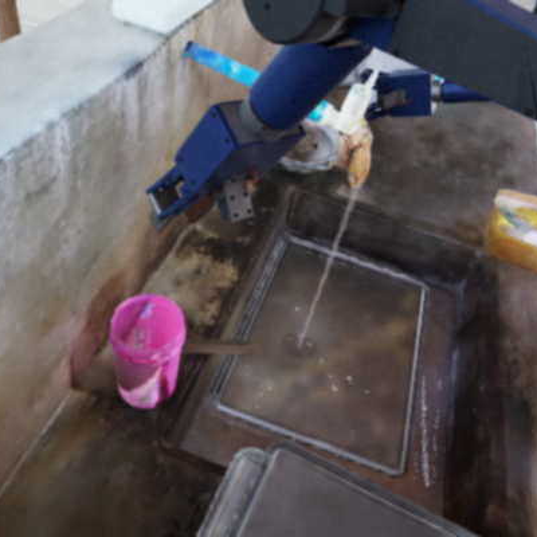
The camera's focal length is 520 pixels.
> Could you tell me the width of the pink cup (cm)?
7.8 centimeters
